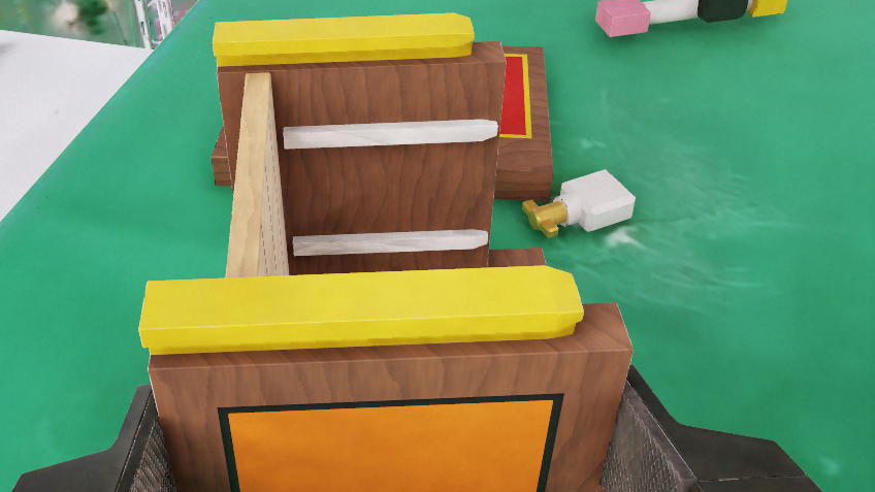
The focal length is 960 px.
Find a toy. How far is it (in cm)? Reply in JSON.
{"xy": [625, 20], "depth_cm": 41.2}
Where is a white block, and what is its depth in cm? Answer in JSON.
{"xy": [591, 206], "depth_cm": 32.7}
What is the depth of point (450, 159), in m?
0.249
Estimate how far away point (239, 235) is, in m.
0.185
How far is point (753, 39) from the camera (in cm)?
43.1
